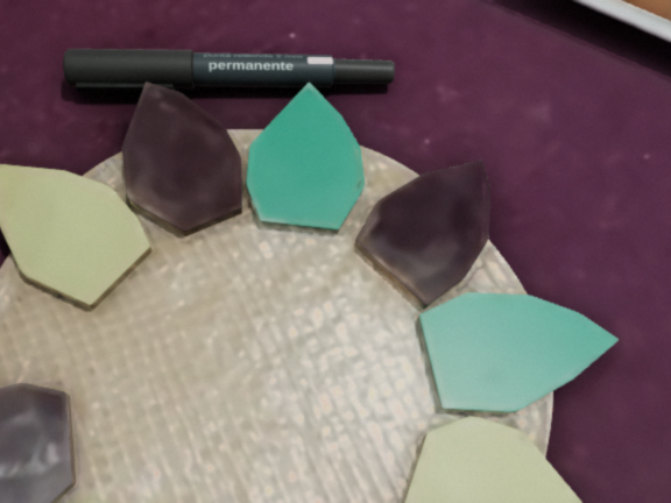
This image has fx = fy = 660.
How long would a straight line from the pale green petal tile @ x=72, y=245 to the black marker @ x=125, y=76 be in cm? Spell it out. Eight centimetres.
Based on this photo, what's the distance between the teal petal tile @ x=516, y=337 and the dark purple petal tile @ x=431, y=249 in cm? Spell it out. Four centimetres.
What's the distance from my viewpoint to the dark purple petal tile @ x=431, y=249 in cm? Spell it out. Twenty-five centimetres.
